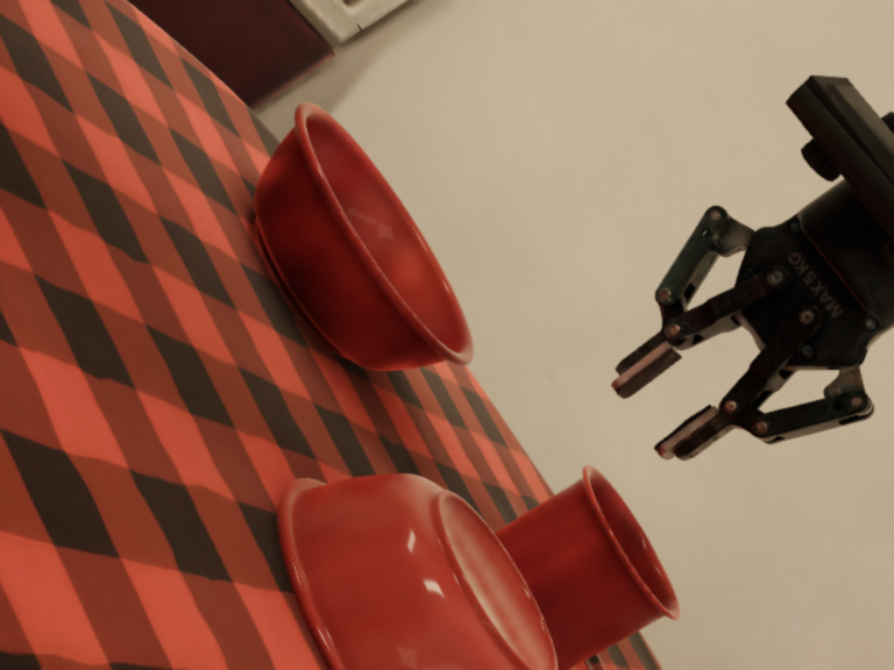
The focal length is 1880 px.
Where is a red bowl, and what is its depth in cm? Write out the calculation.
Pixel: (397, 284)
Edges: (278, 146), (420, 367)
Size in the image = √((420 - 278)² + (367 - 146)²) = 263 px
Actual size ≈ 13.5 cm
Distance from the camera = focal length × actual size / size in the image = 1880 × 13.5 / 263 = 96.5 cm
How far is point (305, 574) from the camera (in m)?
0.732
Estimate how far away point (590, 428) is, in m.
1.495
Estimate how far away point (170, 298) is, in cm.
79.4
